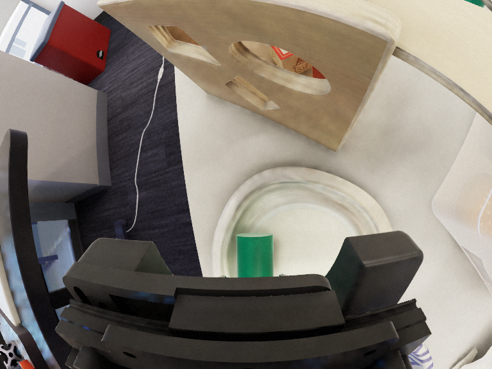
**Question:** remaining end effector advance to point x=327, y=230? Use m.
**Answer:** 0.027 m

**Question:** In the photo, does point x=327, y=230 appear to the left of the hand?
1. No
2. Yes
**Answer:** 1.

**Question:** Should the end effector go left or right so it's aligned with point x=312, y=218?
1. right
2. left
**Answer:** 1.

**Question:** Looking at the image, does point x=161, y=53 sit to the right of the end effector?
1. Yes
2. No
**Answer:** 2.

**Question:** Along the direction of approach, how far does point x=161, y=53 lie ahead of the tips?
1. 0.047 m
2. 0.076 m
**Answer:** 1.

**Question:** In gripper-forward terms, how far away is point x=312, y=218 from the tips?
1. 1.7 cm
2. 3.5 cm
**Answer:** 2.

